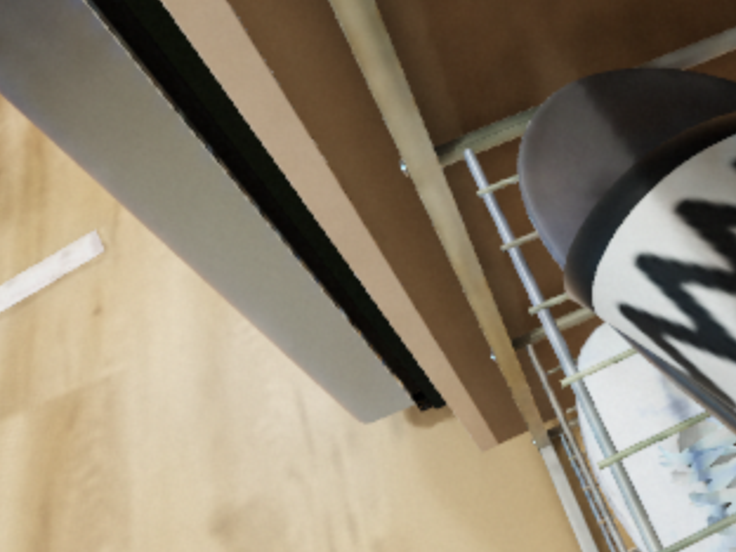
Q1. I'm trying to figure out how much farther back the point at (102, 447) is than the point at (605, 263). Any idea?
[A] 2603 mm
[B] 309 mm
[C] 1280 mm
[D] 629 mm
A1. [D]

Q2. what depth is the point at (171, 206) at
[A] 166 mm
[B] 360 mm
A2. [B]

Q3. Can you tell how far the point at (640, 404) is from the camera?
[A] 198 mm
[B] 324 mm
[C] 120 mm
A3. [B]

